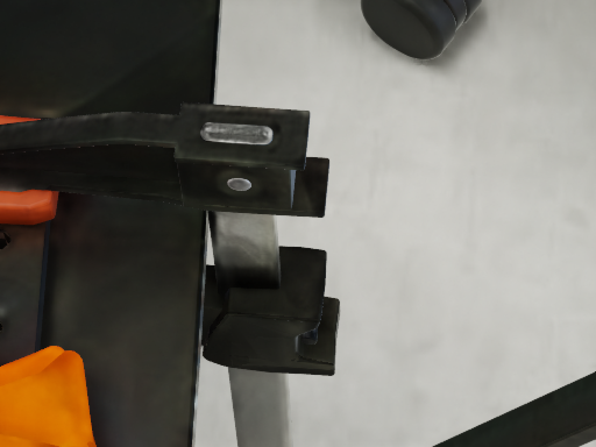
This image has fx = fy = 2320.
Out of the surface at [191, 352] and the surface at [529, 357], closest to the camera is the surface at [191, 352].
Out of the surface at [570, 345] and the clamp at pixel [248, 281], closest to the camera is the clamp at pixel [248, 281].
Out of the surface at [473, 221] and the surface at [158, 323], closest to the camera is the surface at [158, 323].
